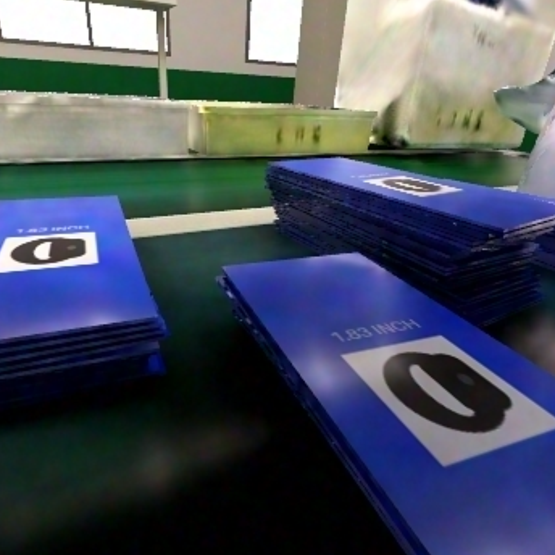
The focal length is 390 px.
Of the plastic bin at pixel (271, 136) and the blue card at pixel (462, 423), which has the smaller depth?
The blue card
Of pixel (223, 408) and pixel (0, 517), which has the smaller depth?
Pixel (0, 517)
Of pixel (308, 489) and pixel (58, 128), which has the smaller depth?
Pixel (308, 489)
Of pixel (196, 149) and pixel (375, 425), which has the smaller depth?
Pixel (375, 425)
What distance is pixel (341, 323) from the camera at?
Around 4.5 inches
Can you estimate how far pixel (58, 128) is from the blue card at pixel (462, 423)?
Around 20.0 inches
